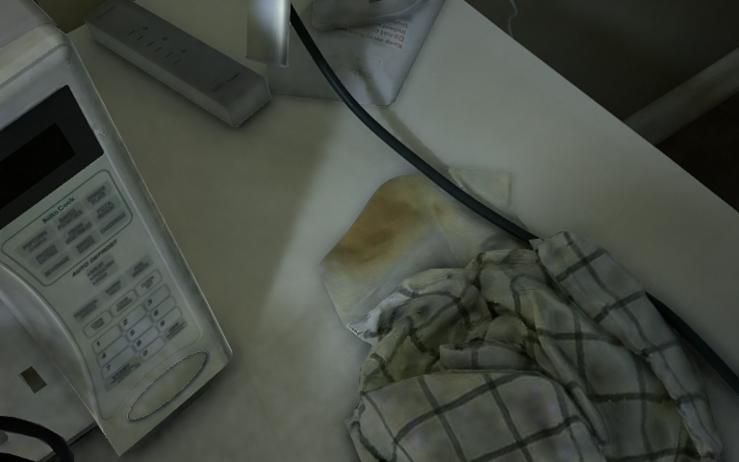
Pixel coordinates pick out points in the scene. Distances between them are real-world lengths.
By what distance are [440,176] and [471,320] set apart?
5.10 inches

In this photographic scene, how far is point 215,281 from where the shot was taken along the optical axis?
72.5 cm

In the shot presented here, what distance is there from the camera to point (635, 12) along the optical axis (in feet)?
5.076

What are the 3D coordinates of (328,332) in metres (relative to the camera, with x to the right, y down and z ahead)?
(-0.029, 0.073, 0.682)

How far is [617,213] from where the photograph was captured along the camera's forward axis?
2.327 ft

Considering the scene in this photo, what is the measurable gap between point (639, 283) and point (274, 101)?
36.6cm

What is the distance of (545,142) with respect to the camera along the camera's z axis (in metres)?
0.763

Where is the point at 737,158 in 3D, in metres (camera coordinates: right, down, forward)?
(0.653, -0.129, 1.678)

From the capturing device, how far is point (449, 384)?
0.583m

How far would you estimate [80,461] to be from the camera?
2.121 feet

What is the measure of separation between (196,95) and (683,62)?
1171 millimetres

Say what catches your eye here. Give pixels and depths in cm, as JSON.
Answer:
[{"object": "power strip", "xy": [206, 89], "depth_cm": 82.3}, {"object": "power cable", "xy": [374, 124], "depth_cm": 75.0}]

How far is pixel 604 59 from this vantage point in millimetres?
1578

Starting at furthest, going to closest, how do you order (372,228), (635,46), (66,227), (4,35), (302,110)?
(635,46), (302,110), (372,228), (66,227), (4,35)

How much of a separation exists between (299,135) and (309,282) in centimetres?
15.6

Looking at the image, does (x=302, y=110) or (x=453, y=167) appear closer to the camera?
(x=453, y=167)

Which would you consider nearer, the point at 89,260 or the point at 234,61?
the point at 89,260

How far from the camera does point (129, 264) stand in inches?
21.17
